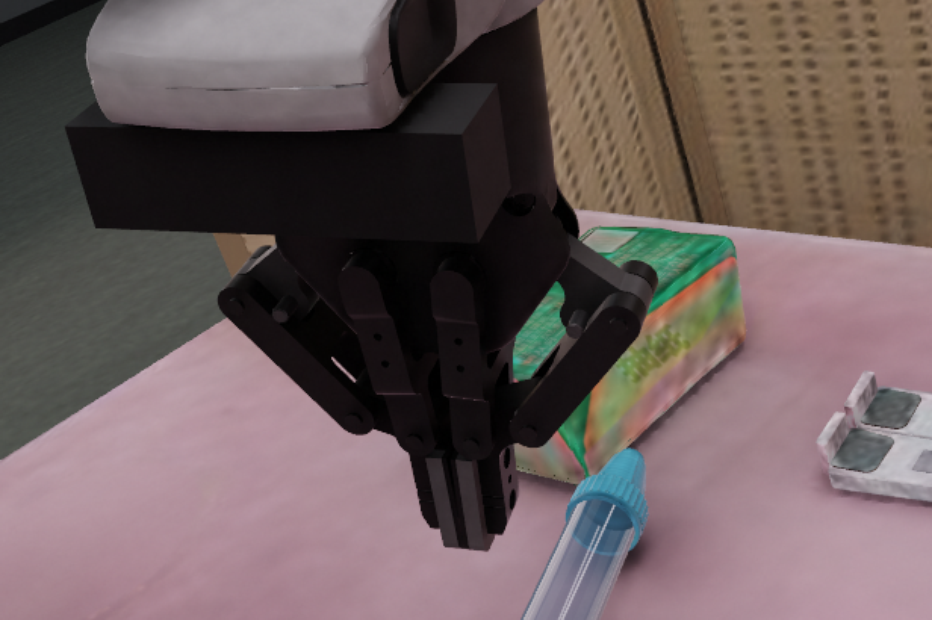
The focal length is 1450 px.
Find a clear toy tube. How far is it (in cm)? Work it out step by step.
Location: (618, 508)
Edges: (562, 528), (626, 554)
Apparent size = sqrt((626 - 562)^2 + (554 - 528)^2) = 69 px
Real size ≈ 2.7 cm
Distance = focal length * real size / apparent size = 1450 * 2.7 / 69 = 56.7 cm
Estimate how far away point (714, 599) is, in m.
0.547
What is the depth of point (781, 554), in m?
0.560
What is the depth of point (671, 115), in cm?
127.6
